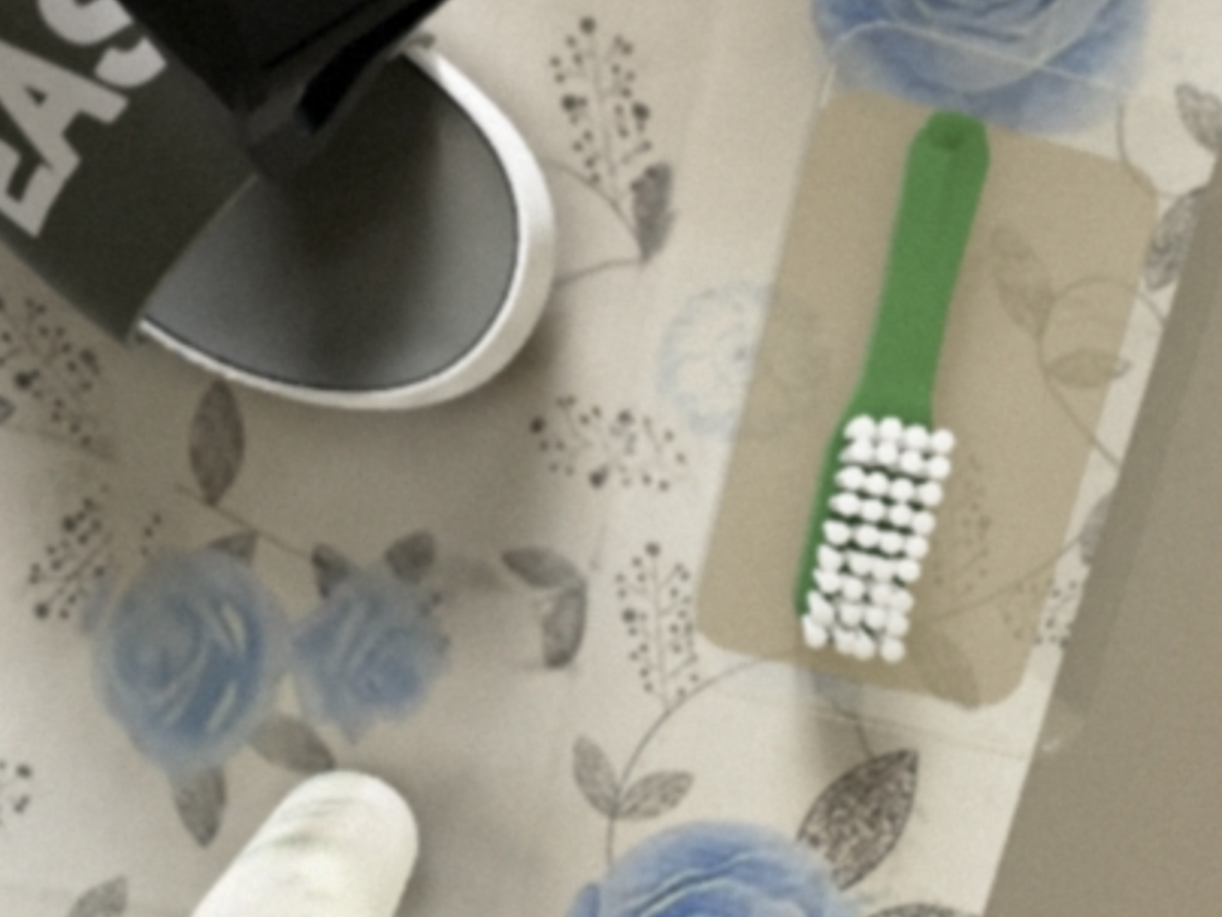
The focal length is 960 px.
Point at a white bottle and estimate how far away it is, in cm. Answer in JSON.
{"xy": [337, 827], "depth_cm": 24.7}
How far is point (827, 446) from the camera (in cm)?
27.5
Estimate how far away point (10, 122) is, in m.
0.189
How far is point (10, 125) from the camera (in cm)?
19.0
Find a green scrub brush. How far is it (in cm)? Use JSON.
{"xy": [905, 355], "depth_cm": 26.8}
